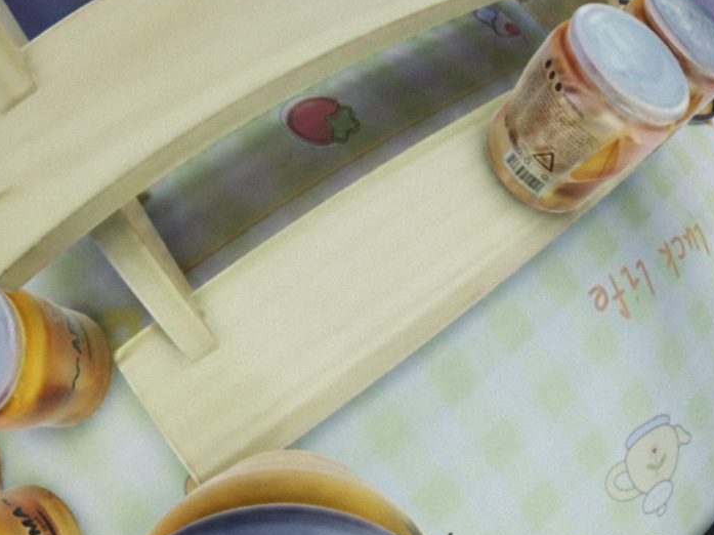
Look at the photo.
(1) What's the camera depth reading for the spot at pixel (x=370, y=124)?
A) 28 cm
B) 40 cm
Solution: A
(2) How far away from the viewer does the spot at pixel (x=674, y=442) sit?
A) 25 cm
B) 39 cm
Solution: A
(3) Check if the spot at pixel (x=285, y=140) is closer to camera than the spot at pixel (x=472, y=453).
A) Yes
B) No
Solution: B
(4) does the spot at pixel (x=530, y=64) exceed 40 cm in distance from the camera
A) Yes
B) No
Solution: B
(5) Kindly provide the distance between the spot at pixel (x=399, y=160) and the spot at pixel (x=472, y=453).
A) 7 cm
B) 16 cm
Solution: B
(6) hey which is further back, the spot at pixel (x=368, y=39) or the spot at pixel (x=399, y=160)
A) the spot at pixel (x=399, y=160)
B) the spot at pixel (x=368, y=39)
Solution: A
(7) Estimate how far the spot at pixel (x=674, y=442) lies from the spot at pixel (x=530, y=64) in the physical scene.
A) 25 cm
B) 50 cm
Solution: A
